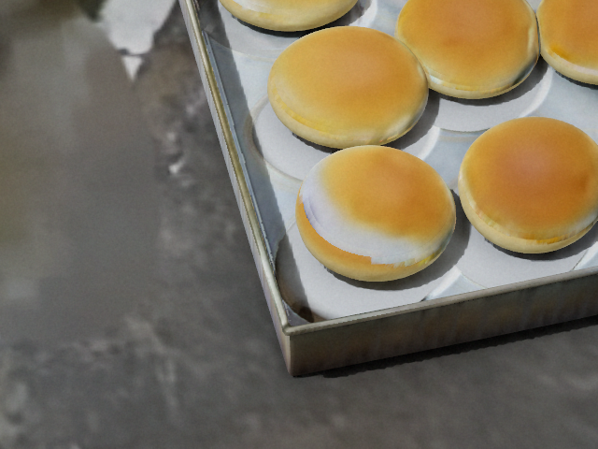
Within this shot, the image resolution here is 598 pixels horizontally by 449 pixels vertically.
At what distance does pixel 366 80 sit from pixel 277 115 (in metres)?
0.070

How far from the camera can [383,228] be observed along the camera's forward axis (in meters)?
1.467

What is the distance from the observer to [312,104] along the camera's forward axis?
1.538 m

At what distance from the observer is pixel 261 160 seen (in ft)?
5.112

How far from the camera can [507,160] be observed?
1.510 m

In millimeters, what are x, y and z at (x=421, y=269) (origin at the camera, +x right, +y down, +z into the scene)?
(85, 31, 1490)

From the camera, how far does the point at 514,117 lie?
1.582 metres

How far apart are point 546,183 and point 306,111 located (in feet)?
0.587

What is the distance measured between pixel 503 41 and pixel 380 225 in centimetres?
19.4

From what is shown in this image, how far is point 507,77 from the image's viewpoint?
61.78 inches

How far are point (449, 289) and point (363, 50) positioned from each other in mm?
190

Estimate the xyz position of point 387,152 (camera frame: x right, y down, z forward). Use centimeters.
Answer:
(6.2, -5.1, 151.2)

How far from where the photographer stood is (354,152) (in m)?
1.510

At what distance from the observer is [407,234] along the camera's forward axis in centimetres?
146.9

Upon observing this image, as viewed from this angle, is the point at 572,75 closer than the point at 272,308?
No

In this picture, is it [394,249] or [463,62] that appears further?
[463,62]

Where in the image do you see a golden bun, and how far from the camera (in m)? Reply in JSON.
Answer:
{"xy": [505, 166], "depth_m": 1.507}
